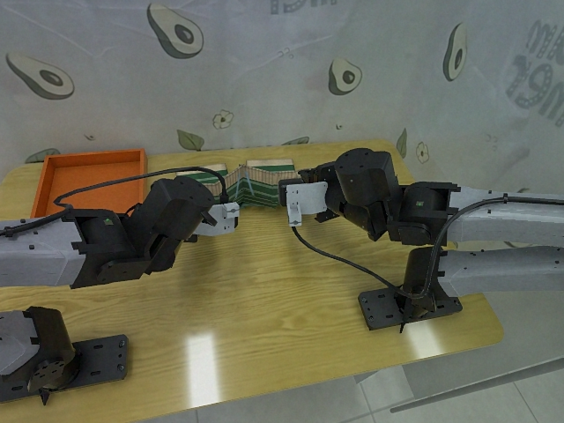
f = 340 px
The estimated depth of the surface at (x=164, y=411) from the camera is 0.53 m.
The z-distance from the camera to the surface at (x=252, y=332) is 0.62 m.
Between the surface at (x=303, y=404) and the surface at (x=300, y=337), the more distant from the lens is the surface at (x=303, y=404).
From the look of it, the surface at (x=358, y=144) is 0.95 m from the camera.
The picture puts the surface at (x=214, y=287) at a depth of 0.66 m.
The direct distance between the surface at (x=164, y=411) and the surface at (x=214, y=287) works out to 0.22 m.
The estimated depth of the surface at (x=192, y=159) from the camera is 0.85 m.
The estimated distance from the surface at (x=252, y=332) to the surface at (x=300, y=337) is 0.09 m.
